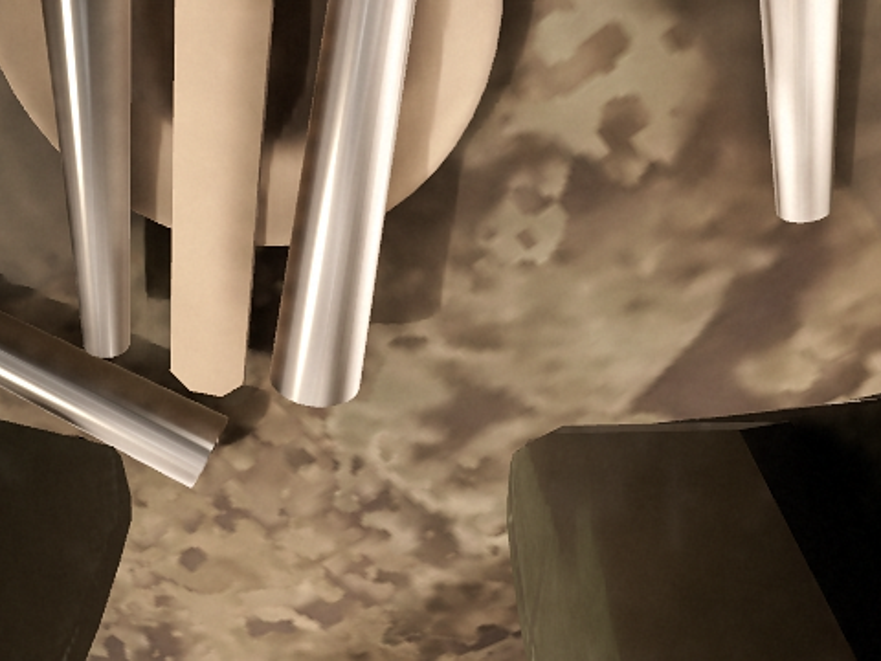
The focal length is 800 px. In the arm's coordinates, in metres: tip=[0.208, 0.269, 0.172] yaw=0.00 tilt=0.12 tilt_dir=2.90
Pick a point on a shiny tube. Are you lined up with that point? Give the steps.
Shiny tube: at (373, 50)
Where the gripper would land: (390, 171)
Error right in the image ~ -0.002 m
Error up in the image ~ 0.024 m
Image right, in the arm's axes = (cos(yaw), sin(yaw)) = (cos(0.00), sin(0.00)) = (1.000, 0.000)
Image up, in the arm's axes = (-sin(yaw), cos(yaw)) = (0.000, 1.000)
Move = error right * image right + error up * image up = -0.002 * (1.000, 0.000) + 0.024 * (0.000, 1.000) = (-0.002, 0.024) m
Target = tip + move = (0.208, 0.269) + (-0.002, 0.024) = (0.206, 0.293) m
Distance to move = sqrt((-0.002)**2 + 0.024**2) = 0.024 m
Lined up (within 0.02 m)? 0.024 >= 0.02, so no
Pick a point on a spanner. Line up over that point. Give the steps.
Spanner: at (230, 105)
Where the gripper would land: (390, 171)
Error right in the image ~ -0.032 m
Error up in the image ~ 0.011 m
Image right, in the arm's axes = (cos(yaw), sin(yaw)) = (cos(0.00), sin(0.00)) = (1.000, 0.000)
Image up, in the arm's axes = (-sin(yaw), cos(yaw)) = (0.000, 1.000)
Move = error right * image right + error up * image up = -0.032 * (1.000, 0.000) + 0.011 * (0.000, 1.000) = (-0.032, 0.011) m
Target = tip + move = (0.208, 0.269) + (-0.032, 0.011) = (0.176, 0.280) m
Distance to move = sqrt((-0.032)**2 + 0.011**2) = 0.034 m
Lined up already (within 0.02 m)? 0.034 >= 0.02, so no
